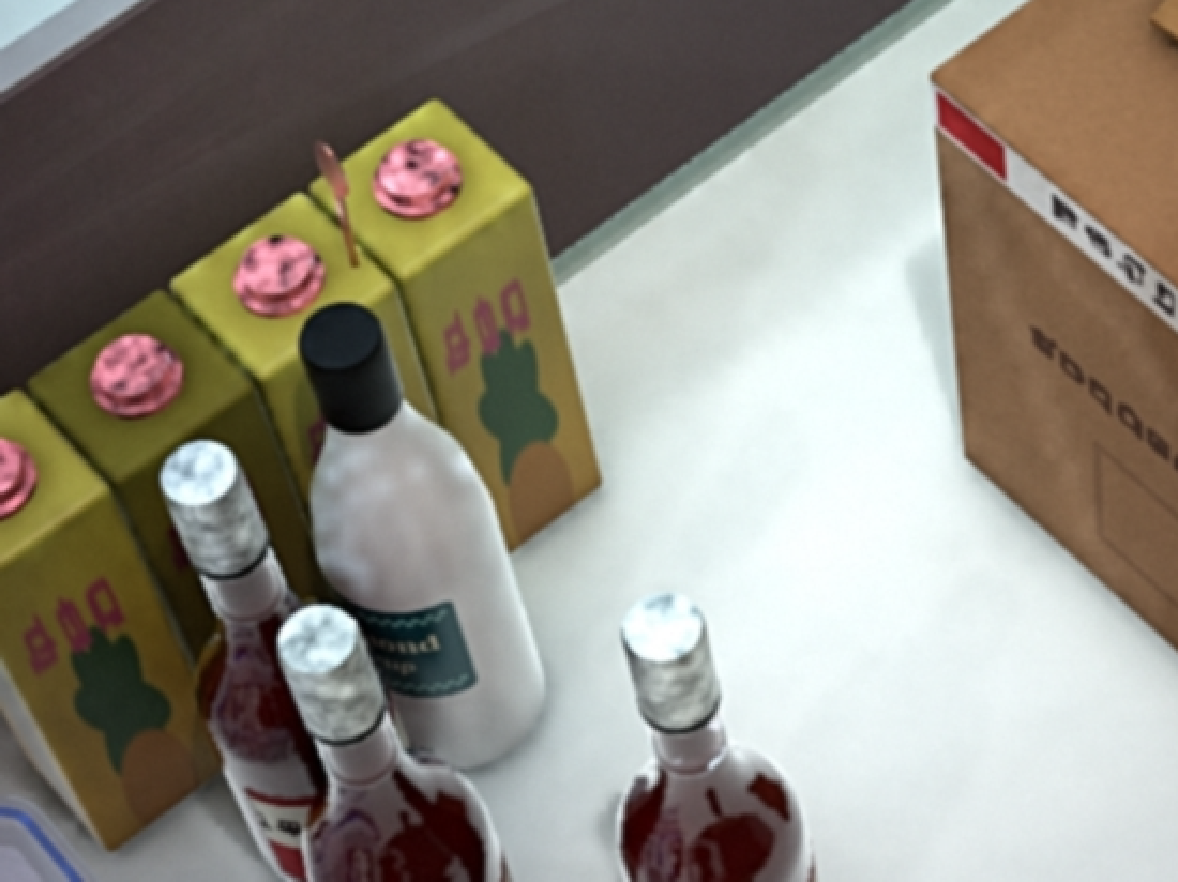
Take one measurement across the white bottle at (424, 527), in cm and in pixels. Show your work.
Physical span ≈ 7.8 cm
Edges: (317, 560), (494, 507)
Span in pixels = sqrt((494 - 317)^2 + (560 - 507)^2) = 185 px
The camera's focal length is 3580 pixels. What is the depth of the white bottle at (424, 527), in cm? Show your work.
Depth = focal length * physical span / span in pixels = 3580 * 7.8 / 185 = 150.9 cm
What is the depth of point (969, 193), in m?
1.507
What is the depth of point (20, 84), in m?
1.427
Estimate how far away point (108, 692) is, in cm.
153.9
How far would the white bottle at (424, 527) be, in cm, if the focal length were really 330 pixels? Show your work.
Depth = focal length * physical span / span in pixels = 330 * 7.8 / 185 = 13.9 cm
